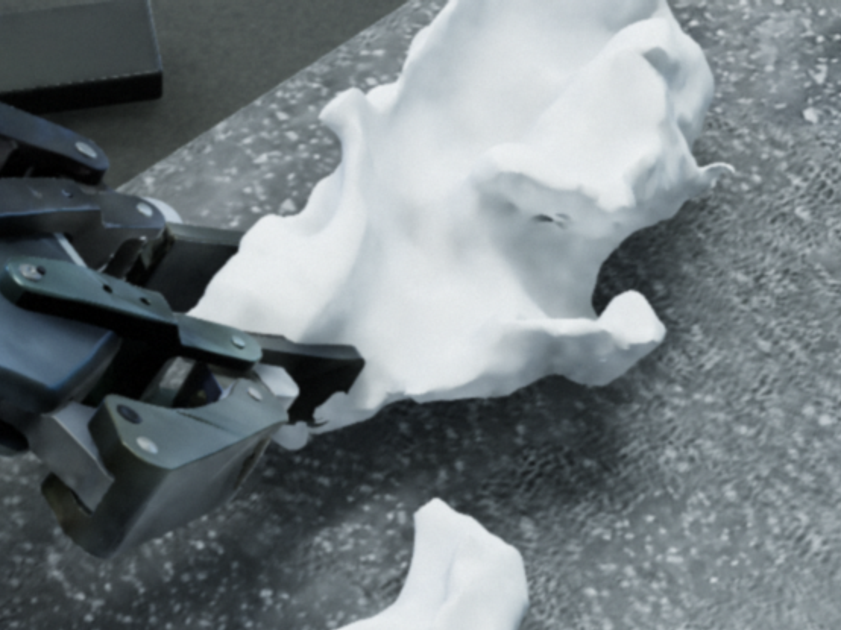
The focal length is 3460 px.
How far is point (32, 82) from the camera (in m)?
2.071
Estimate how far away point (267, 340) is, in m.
0.781
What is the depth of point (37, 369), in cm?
71.7
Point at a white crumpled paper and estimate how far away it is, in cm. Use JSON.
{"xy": [419, 199], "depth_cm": 82.5}
